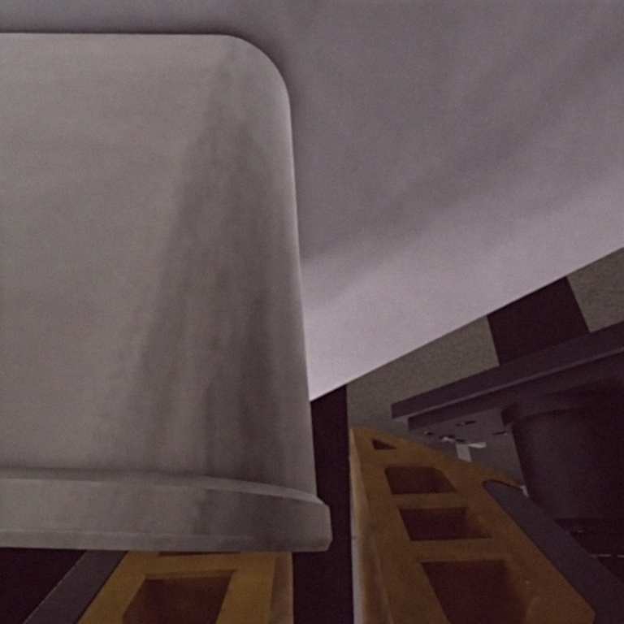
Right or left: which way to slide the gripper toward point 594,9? Right.
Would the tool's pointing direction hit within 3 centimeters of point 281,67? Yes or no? No.
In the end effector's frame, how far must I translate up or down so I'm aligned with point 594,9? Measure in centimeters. Up: 9.2 centimeters.
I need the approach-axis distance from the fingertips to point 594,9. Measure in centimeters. 2.4 centimeters.
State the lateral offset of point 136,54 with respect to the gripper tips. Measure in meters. Left: 0.035 meters.
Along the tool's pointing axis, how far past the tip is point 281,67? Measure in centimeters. 3.3 centimeters.
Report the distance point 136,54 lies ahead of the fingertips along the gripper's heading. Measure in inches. 0.7 inches.
